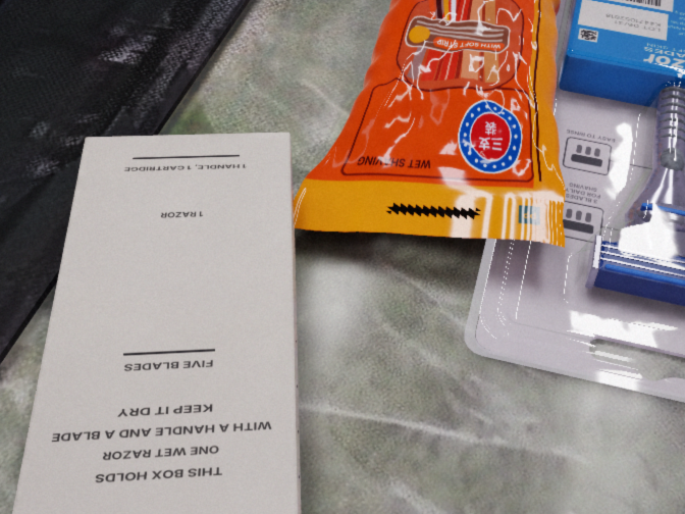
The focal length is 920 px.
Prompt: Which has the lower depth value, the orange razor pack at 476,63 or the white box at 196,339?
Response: The white box sits closer.

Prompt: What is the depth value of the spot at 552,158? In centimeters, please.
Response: That's 26.9 centimeters.

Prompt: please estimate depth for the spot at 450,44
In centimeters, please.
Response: Its depth is about 29.6 centimeters.

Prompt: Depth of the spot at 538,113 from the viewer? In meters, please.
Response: 0.274 meters from the camera.

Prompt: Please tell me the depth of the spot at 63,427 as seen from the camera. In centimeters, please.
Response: The camera is 19.9 centimeters from the spot at 63,427.

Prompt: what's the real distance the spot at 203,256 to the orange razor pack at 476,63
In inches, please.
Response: That's roughly 4.5 inches.

